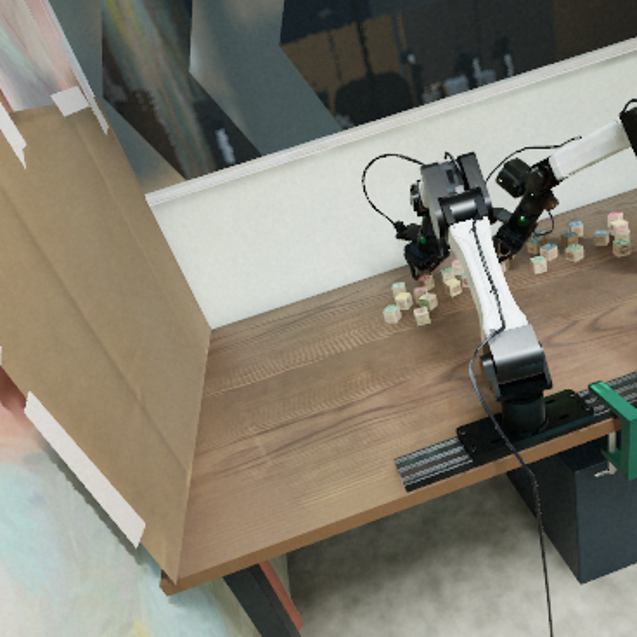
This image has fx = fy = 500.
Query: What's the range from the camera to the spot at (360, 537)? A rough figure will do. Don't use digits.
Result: one hundred fifty-six centimetres
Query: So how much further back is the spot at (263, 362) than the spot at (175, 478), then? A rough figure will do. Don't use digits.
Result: thirty-five centimetres
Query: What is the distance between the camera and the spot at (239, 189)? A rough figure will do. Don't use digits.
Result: one hundred thirty centimetres
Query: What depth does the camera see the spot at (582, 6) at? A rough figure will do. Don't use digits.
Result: one hundred twenty-five centimetres
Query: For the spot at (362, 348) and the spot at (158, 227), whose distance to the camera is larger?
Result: the spot at (158, 227)
